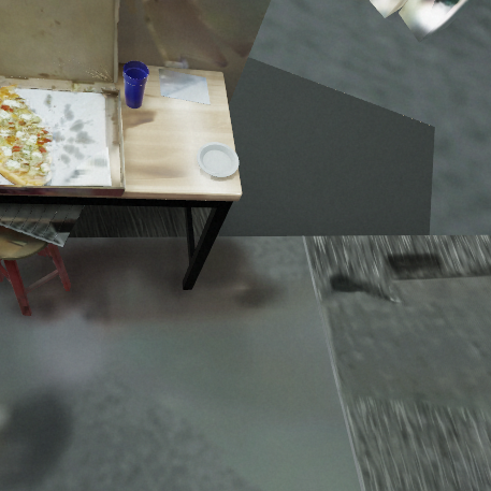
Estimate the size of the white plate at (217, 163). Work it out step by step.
Real size ~ 15.2 cm
Opposite edges: (196, 159), (238, 159)
Size in the image = 238 - 196 = 42 px
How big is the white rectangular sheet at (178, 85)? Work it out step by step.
Real size ~ 18.8 cm
Opposite edges: (160, 82), (208, 91)
Size in the image = sqrt((208 - 160)**2 + (91 - 82)**2) = 49 px
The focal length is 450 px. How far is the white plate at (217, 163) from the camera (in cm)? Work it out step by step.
Distance = focal length * real size / size in the image = 450 * 15.2 / 42 = 162.9 cm
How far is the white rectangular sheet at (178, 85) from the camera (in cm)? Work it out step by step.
Distance = focal length * real size / size in the image = 450 * 18.8 / 49 = 172.7 cm
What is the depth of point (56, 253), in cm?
192.1
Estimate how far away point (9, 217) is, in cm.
168.2
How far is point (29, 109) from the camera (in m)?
1.551
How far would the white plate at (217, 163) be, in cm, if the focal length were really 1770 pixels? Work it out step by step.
Distance = focal length * real size / size in the image = 1770 * 15.2 / 42 = 640.6 cm
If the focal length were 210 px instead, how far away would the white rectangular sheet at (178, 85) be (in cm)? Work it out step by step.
Distance = focal length * real size / size in the image = 210 * 18.8 / 49 = 80.6 cm
